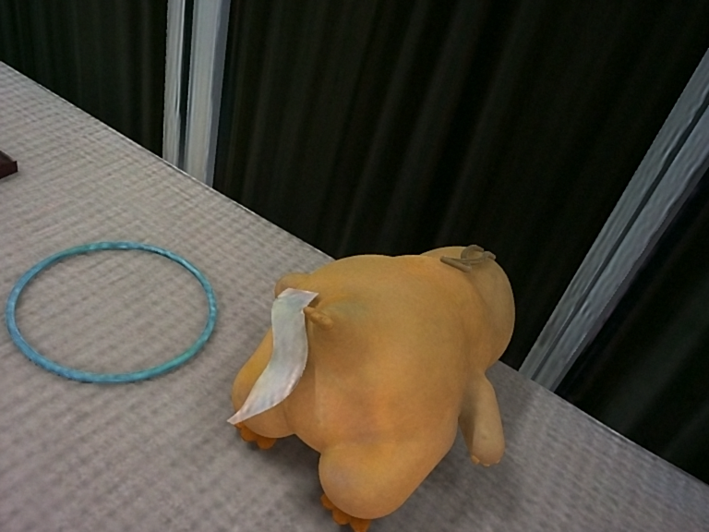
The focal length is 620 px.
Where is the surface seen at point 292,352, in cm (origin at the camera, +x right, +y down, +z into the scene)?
(-3.0, 4.2, 30.3)

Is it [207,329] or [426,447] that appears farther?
[207,329]

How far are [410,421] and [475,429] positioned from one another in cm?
5.2

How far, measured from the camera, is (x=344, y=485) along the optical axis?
306 millimetres

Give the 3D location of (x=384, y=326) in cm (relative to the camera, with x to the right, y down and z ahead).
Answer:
(1.5, 3.0, 30.4)

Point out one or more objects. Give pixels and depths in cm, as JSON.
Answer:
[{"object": "yellow plush toy", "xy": [429, 334], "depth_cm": 31.4}, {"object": "blue ring", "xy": [12, 324], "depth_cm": 37.8}]

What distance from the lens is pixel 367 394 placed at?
11.73 inches

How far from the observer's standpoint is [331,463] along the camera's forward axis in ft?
1.02

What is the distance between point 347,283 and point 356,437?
0.08 meters

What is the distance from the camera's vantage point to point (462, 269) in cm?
37.2

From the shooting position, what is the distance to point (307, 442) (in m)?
0.33

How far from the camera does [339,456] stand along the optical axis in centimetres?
31.1

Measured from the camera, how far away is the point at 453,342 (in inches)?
12.79

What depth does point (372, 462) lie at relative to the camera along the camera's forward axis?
0.31 metres

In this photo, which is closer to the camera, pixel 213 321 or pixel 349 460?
pixel 349 460

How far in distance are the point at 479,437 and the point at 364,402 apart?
7.9cm

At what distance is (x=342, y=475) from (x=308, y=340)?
2.74 inches

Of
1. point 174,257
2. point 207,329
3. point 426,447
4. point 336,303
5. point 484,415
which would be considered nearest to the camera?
point 336,303
